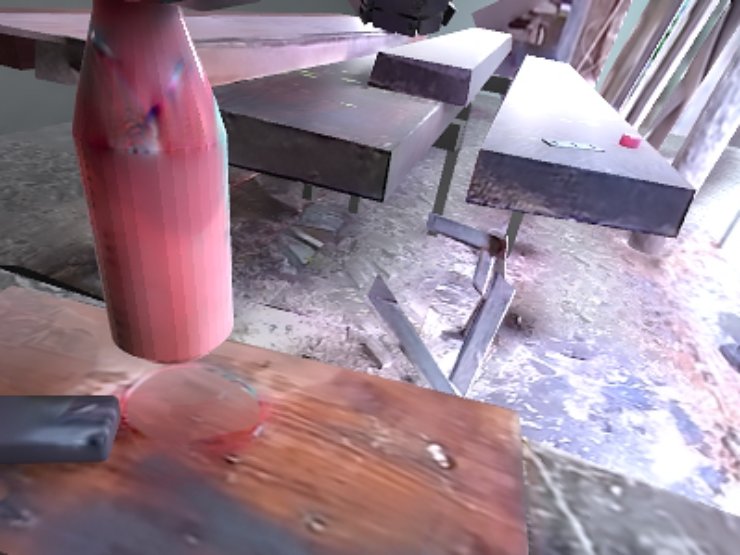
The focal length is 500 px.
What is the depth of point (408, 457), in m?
0.254
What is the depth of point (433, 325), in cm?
176.7
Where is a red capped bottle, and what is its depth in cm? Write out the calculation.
Pixel: (167, 158)
Edge pixels: (145, 1), (158, 363)
Apparent size = sqrt((158 - 145)^2 + (363 - 1)^2) = 362 px
Physical size: about 13.9 cm
Depth = focal length * physical size / apparent size = 500 * 13.9 / 362 = 19.2 cm
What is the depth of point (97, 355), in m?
0.285
